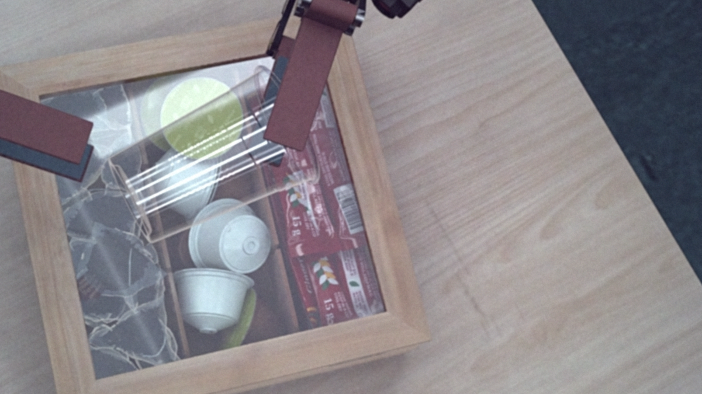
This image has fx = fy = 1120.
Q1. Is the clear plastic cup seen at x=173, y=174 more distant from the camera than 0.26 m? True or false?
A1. True

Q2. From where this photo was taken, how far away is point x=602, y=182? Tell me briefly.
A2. Maybe 0.839 m.

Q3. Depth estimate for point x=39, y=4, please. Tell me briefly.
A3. Estimated at 0.808 m.

